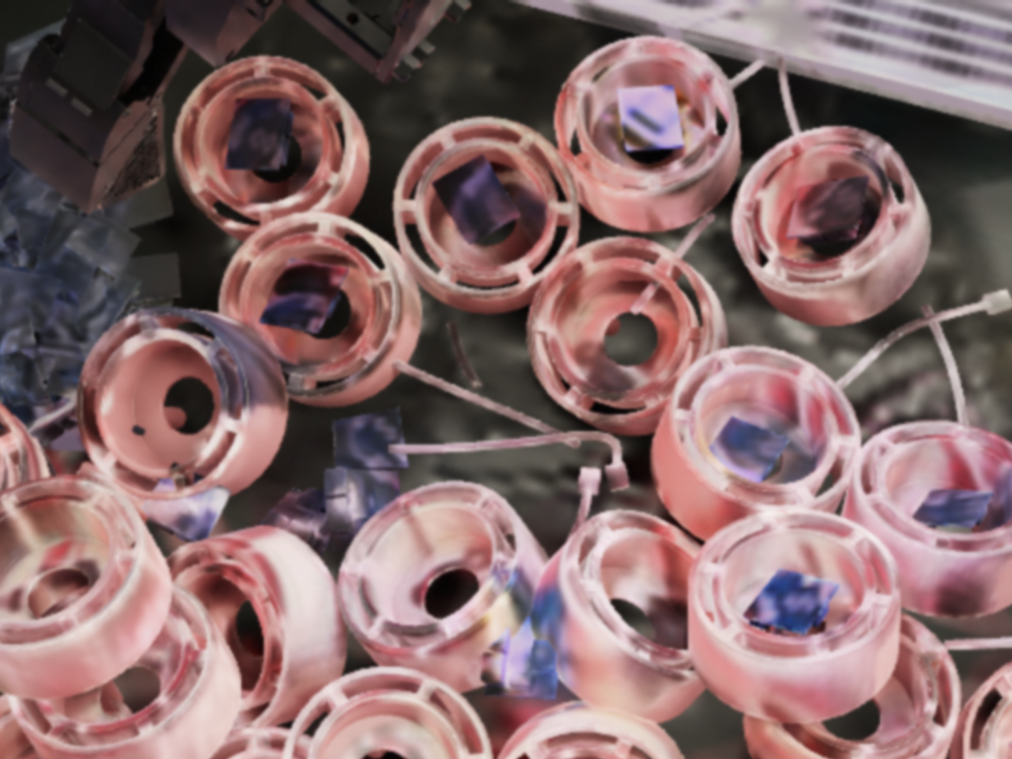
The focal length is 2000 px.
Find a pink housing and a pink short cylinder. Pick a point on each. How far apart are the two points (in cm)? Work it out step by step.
Pink housing: pixel (850, 567), depth ≈ 53.3 cm
Pink short cylinder: pixel (227, 157), depth ≈ 61.5 cm
Gap across the image ≈ 22.1 cm
Depth gap = 61.5 − 53.3 = 8.2 cm
Total distance = √(gap across the image² + depth gap²) = √(22.1² + 8.2²) = 23.6 cm
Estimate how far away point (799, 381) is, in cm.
56.9
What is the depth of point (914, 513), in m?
0.551
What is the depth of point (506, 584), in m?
0.548
